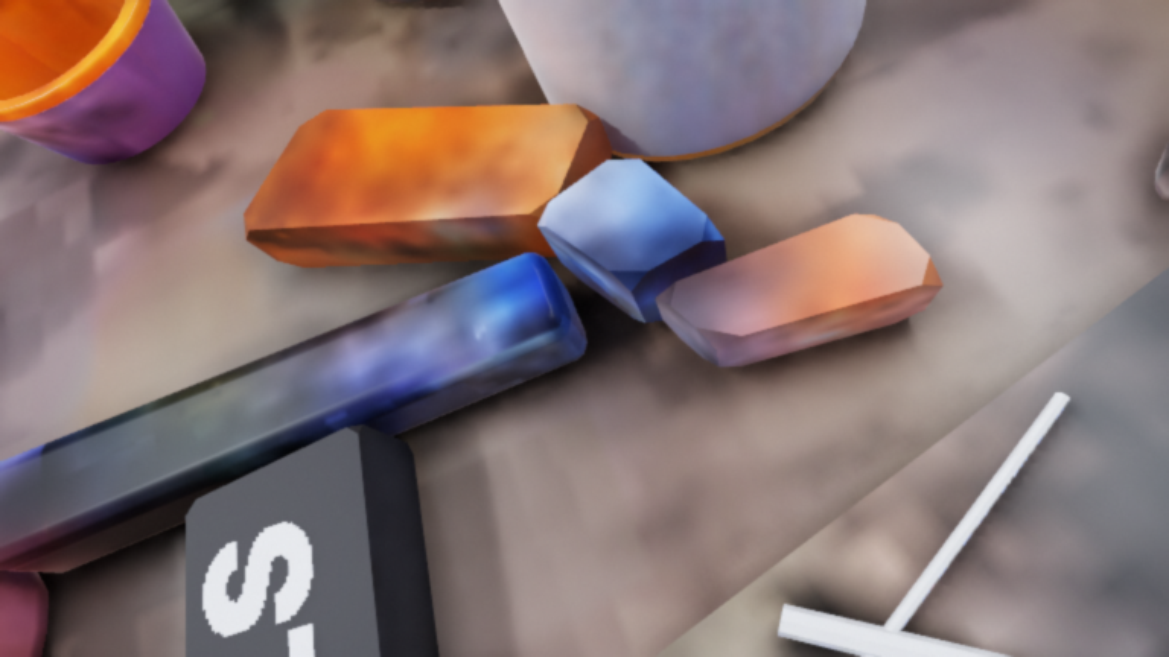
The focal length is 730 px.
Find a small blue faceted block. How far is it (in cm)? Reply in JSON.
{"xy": [615, 254], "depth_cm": 11.5}
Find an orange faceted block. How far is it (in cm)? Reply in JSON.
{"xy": [448, 168], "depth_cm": 13.6}
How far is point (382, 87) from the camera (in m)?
0.173
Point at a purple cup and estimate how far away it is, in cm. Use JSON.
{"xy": [121, 110], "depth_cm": 17.0}
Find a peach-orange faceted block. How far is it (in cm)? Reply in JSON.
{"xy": [837, 272], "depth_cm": 11.0}
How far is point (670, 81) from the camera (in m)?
0.122
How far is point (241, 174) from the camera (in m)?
0.174
